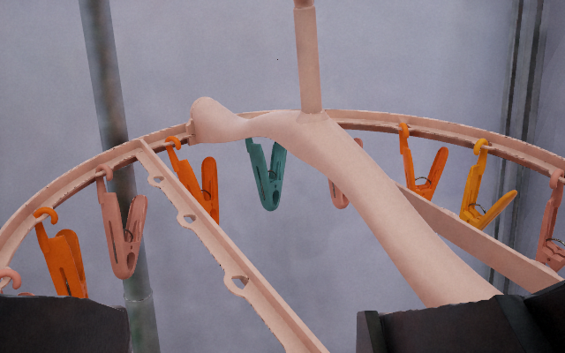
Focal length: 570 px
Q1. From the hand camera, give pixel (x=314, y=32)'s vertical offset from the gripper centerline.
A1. Up: 0.8 cm

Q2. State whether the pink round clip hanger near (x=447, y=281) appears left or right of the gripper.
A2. Right

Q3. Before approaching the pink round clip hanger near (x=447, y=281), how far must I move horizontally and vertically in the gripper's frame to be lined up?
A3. Right: 6.8 cm, then down: 6.2 cm

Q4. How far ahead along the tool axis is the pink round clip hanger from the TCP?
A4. 8.6 cm

